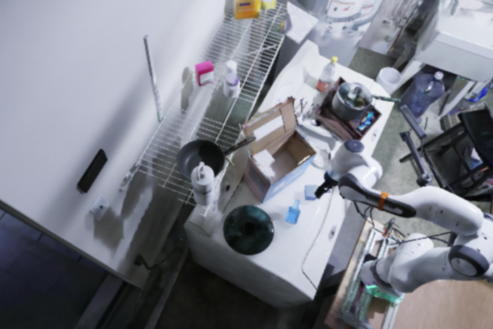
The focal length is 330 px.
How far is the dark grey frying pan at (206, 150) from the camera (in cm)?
136.1
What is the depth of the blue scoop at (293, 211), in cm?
167.9
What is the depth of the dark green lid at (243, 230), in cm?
157.9
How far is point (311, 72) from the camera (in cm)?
206.4
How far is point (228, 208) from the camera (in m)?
1.618
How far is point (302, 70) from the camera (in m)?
1.983
